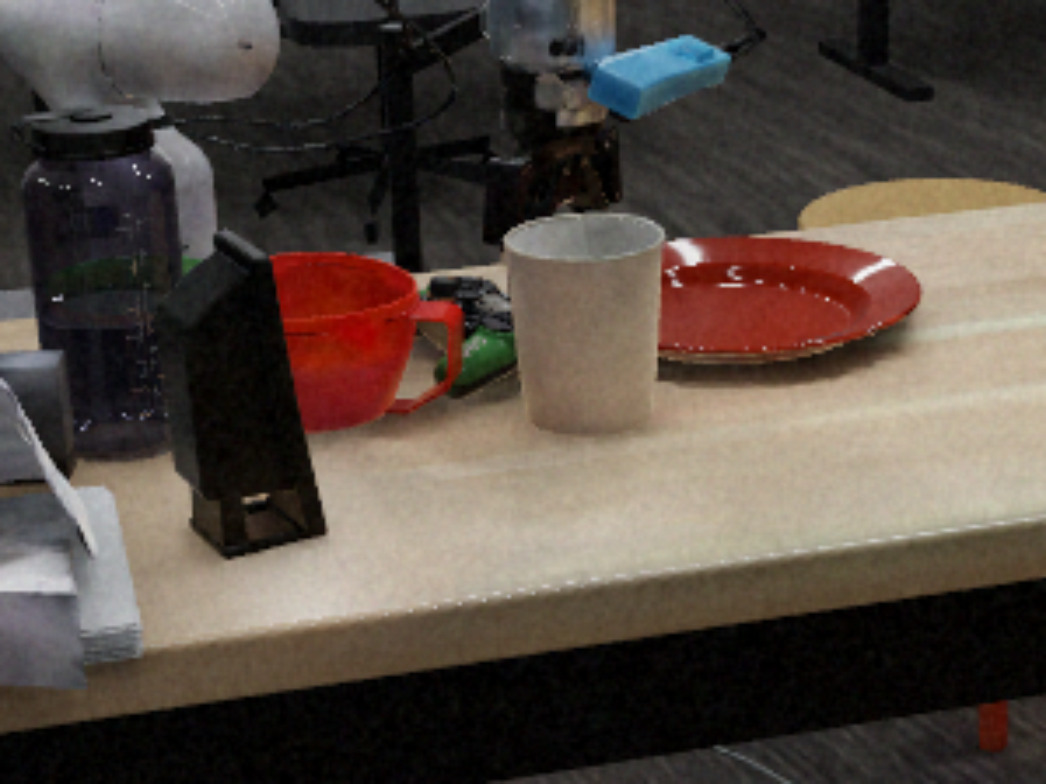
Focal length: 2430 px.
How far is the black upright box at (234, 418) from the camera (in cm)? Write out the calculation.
Real size ≈ 16.2 cm
Opposite edges: (201, 263), (262, 550)
Size in pixels = √((262 - 201)² + (550 - 263)²) = 293 px
Distance from the camera = focal length × real size / size in pixels = 2430 × 16.2 / 293 = 134.4 cm
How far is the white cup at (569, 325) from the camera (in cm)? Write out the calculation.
Real size ≈ 8.6 cm
Opposite edges: (515, 325), (656, 325)
Size in pixels = 656 - 515 = 141 px
Distance from the camera = focal length × real size / size in pixels = 2430 × 8.6 / 141 = 148.2 cm
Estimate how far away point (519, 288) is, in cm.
147.0
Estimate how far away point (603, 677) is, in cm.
132.7
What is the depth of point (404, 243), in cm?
247.3
